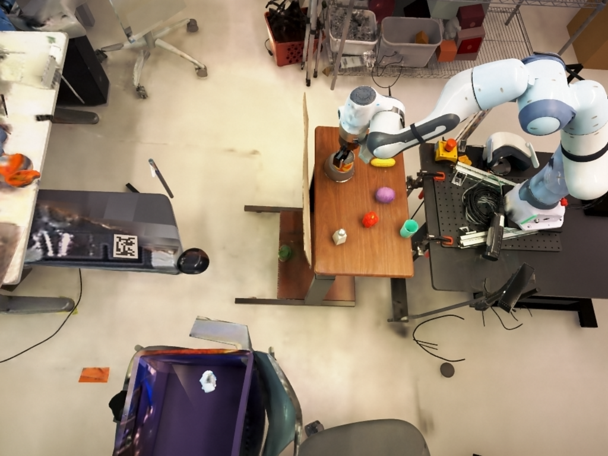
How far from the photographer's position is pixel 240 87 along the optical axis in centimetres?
262.7

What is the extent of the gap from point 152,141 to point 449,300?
187.1cm

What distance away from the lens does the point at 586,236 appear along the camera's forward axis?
159.4 centimetres

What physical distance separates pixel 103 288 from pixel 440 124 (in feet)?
5.82

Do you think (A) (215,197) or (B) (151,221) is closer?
(B) (151,221)

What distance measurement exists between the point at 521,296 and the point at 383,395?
2.948 feet

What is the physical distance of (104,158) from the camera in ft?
7.74

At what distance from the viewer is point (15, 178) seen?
154.3 cm

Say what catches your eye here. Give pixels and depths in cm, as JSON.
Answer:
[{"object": "coiled black cable", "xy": [487, 222], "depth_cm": 152.2}, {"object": "tripod", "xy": [313, 8], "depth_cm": 217.4}, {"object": "swivel chair", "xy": [136, 18], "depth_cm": 199.8}, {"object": "cardboard sheet", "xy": [305, 227], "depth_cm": 134.7}]

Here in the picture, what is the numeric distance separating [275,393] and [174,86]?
78.13 inches

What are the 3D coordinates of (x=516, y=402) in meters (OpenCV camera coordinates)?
(1.040, 0.854, 2.064)

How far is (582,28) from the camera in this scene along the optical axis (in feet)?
7.66

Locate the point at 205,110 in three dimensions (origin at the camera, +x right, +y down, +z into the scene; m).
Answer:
(-0.593, -0.707, 2.539)

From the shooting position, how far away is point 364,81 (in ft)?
8.97

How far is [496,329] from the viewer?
7.194 feet

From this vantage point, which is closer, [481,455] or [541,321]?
[481,455]

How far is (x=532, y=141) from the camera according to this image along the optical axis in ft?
8.77

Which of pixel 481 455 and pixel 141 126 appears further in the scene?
pixel 141 126
